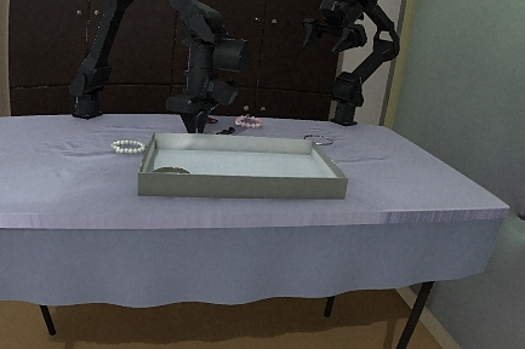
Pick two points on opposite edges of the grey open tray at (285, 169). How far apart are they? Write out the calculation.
Actual size ≈ 36.3 cm
Edge pixels: (140, 163), (341, 170)
Apparent size = √((341 - 140)² + (170 - 163)²) = 201 px
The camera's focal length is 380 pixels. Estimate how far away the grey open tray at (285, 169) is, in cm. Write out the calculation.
Distance = focal length · actual size / apparent size = 380 · 36.3 / 201 = 68.6 cm
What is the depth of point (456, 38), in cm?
125.8
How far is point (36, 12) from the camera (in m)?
1.350
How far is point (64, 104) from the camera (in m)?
1.595
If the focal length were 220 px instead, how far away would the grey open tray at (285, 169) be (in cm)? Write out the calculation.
Distance = focal length · actual size / apparent size = 220 · 36.3 / 201 = 39.7 cm
